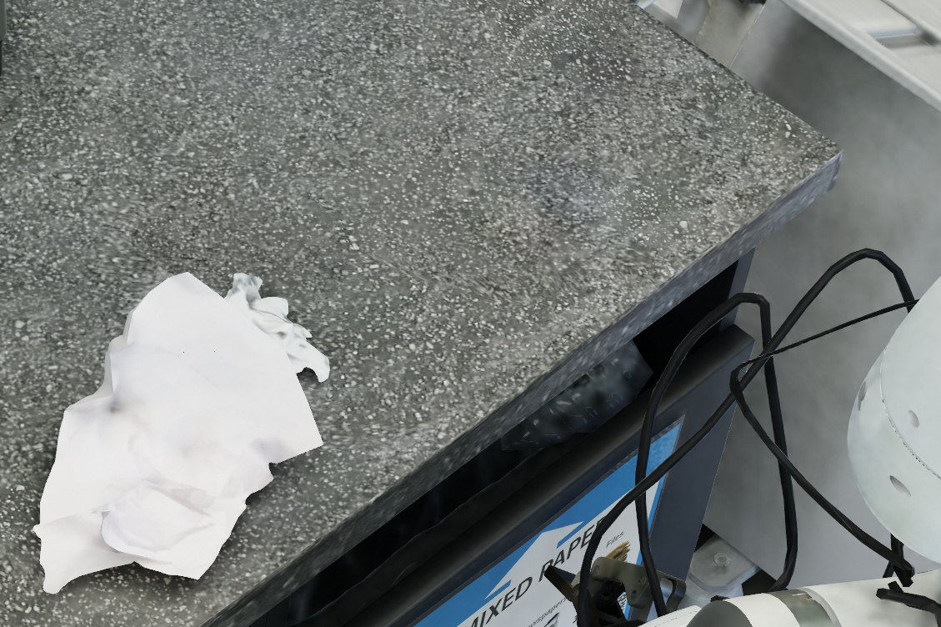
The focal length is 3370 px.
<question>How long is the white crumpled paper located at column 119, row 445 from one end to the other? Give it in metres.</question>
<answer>0.18 m.</answer>
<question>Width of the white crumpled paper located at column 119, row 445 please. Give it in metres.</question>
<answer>0.11 m.</answer>
